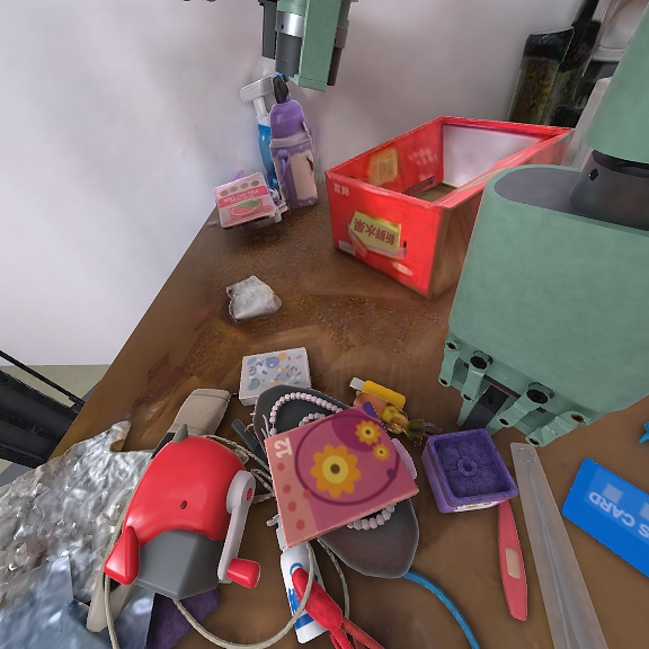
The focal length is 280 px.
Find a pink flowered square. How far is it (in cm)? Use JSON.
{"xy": [335, 456], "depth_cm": 19.5}
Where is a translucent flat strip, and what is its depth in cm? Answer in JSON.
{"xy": [568, 583], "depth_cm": 18.3}
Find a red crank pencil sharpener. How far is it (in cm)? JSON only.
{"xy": [206, 486], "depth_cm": 19.4}
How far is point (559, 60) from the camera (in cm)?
43.3
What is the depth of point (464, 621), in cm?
18.0
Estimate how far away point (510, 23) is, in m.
0.459
